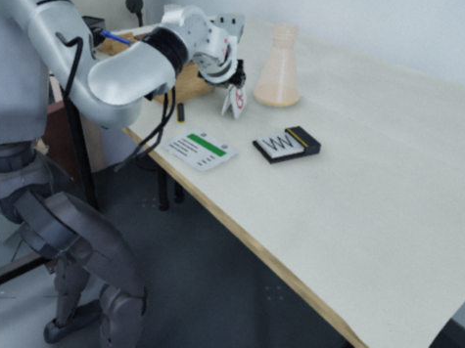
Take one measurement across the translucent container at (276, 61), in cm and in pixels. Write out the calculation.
Physical size ≈ 17.2 cm
Opposite edges: (276, 22), (276, 106)
Size in the image = 106 − 22 = 84 px
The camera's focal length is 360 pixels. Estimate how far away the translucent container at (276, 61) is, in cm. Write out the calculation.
Distance from the camera = focal length × physical size ÷ size in the image = 360 × 17.2 ÷ 84 = 73.7 cm
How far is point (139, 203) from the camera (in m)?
1.70
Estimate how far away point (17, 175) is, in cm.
65.1
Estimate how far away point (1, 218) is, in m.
1.45
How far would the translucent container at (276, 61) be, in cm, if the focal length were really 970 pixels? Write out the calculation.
Distance from the camera = focal length × physical size ÷ size in the image = 970 × 17.2 ÷ 84 = 198.6 cm
